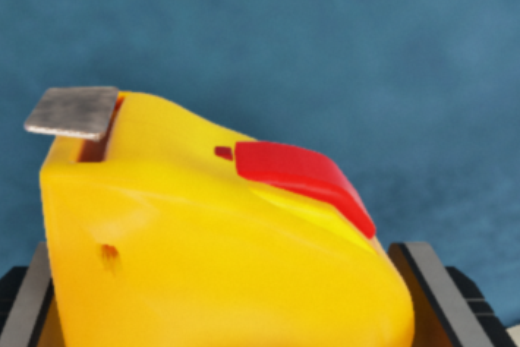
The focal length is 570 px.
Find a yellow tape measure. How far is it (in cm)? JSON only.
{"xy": [179, 311], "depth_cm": 9.2}
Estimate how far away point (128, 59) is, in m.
0.150
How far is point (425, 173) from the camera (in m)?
0.168
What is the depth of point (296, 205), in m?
0.091
